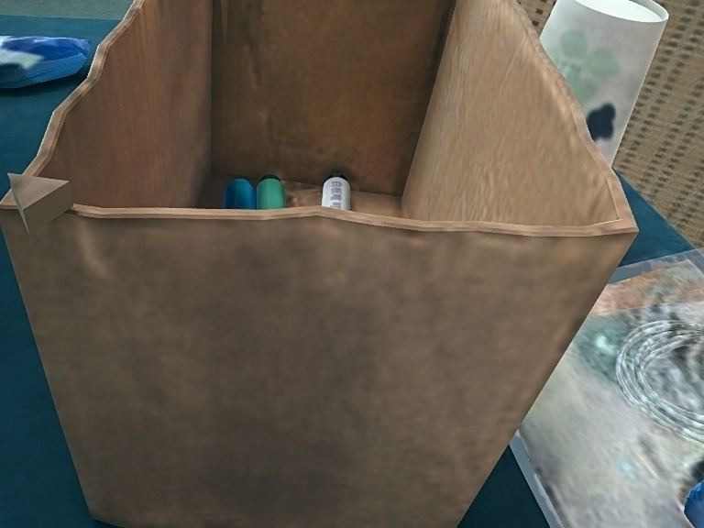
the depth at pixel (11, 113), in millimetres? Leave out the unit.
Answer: 407
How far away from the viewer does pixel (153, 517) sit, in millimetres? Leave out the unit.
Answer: 214
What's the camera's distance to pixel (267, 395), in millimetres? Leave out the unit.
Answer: 166
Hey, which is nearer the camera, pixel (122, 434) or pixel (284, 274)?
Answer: pixel (284, 274)
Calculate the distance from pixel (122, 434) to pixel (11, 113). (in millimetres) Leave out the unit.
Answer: 314
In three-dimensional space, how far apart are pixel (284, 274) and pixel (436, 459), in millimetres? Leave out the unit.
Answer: 85
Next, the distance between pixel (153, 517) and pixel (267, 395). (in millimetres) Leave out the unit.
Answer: 85
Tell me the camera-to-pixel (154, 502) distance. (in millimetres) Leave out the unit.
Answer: 207
